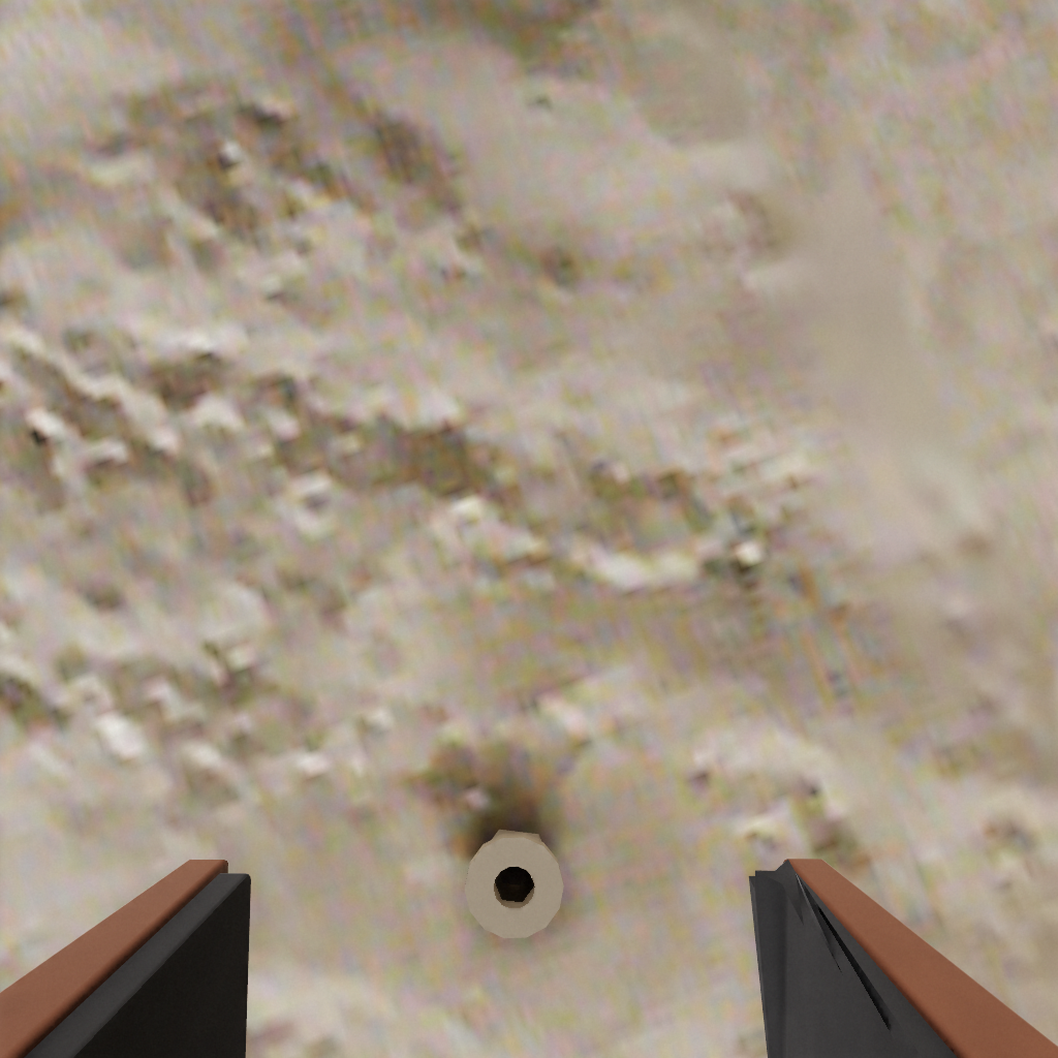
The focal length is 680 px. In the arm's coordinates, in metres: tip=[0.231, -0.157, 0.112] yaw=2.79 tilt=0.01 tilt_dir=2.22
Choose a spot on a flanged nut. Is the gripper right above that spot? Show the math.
Flanged nut: pixel (531, 899)
Where the gripper would land: (510, 855)
Offset right in the picture ≈ 0.002 m
Offset up in the picture ≈ -0.003 m
Picture right, in the arm's axes = (cos(yaw), sin(yaw)) = (cos(2.79), sin(2.79)) = (-0.939, 0.344)
Picture up, in the arm's axes = (-sin(yaw), cos(yaw)) = (-0.344, -0.939)
Move = offset right · picture right + offset up · picture up = 0.002 · (-0.939, 0.344) + (-0.003) · (-0.344, -0.939) = (-0.001, 0.004) m
New position = tip + move = (0.231, -0.157) + (-0.001, 0.004) = (0.230, -0.153) m
Length of the move = √((-0.001)² + 0.004²) = 0.004 m
Lined up (within 0.02 m)? 0.004 < 0.02, so yes
